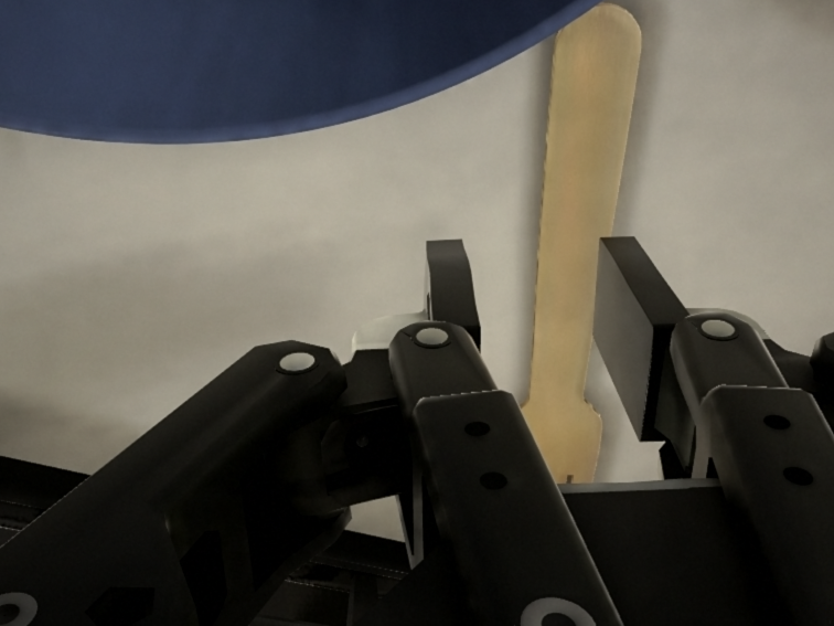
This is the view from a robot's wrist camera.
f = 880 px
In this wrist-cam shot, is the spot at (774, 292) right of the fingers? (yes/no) yes
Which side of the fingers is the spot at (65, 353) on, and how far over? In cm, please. 10.7 cm to the left
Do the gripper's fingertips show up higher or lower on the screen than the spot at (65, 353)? higher
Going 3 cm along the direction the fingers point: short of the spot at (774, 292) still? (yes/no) yes
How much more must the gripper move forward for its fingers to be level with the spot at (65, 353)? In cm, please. roughly 4.5 cm
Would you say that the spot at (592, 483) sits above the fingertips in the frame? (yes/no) no
